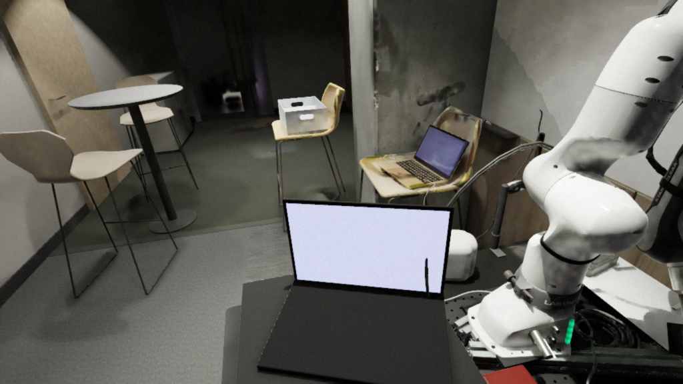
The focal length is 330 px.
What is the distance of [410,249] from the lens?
71.1cm

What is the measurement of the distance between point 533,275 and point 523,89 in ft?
3.85

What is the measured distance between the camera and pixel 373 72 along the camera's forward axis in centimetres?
170.5

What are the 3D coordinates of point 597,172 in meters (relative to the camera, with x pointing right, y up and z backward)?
(0.461, 0.035, -0.595)

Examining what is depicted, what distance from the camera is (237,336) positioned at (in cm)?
83.8

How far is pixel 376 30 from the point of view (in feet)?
5.23

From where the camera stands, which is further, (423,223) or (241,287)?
(241,287)

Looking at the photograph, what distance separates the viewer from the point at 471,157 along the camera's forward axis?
4.790 feet

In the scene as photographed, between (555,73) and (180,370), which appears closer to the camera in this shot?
(555,73)

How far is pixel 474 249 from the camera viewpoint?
3.011ft

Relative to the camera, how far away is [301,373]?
0.60 meters

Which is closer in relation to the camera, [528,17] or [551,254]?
[551,254]

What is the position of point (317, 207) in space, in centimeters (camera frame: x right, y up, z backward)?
(-5.2, -3.2, -70.4)

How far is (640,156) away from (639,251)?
1.051 ft

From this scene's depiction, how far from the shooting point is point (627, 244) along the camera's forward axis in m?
0.51

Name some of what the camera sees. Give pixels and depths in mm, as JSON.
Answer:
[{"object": "gold laptop", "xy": [443, 160], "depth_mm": 1590}, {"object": "yellow chair", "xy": [333, 123], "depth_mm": 2256}, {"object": "grey cable coil", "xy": [596, 316], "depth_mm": 810}]

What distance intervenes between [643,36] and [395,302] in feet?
2.03

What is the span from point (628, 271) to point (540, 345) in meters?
0.49
